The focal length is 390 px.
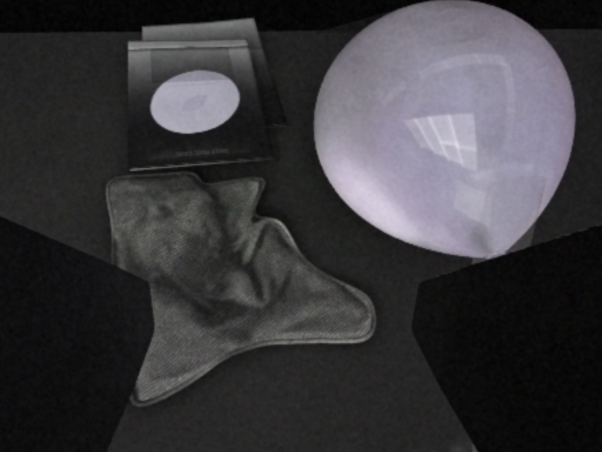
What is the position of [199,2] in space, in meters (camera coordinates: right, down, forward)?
(-0.202, -0.444, 0.716)

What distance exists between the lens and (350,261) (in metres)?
0.326

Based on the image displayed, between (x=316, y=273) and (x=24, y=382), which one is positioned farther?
(x=316, y=273)

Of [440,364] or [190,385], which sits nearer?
[440,364]

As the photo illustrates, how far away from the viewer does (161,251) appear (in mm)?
275

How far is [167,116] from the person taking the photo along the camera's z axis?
1.110 ft

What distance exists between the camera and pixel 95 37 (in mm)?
389

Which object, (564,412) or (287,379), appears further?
(287,379)

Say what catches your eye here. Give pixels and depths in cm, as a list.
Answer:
- balloon (441,108): 22.0 cm
- dark gray cloth (194,277): 28.2 cm
- face mask packet (182,88): 35.7 cm

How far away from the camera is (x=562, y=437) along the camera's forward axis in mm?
46

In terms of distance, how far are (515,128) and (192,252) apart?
0.220m

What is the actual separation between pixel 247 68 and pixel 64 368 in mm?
392

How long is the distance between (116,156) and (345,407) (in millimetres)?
269

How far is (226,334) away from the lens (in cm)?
26.0

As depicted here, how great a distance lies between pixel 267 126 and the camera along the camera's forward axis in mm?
371

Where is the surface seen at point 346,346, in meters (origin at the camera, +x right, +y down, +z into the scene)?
(0.031, 0.085, 0.293)

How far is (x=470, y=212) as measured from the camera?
237 millimetres

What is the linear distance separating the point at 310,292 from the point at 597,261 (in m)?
0.268
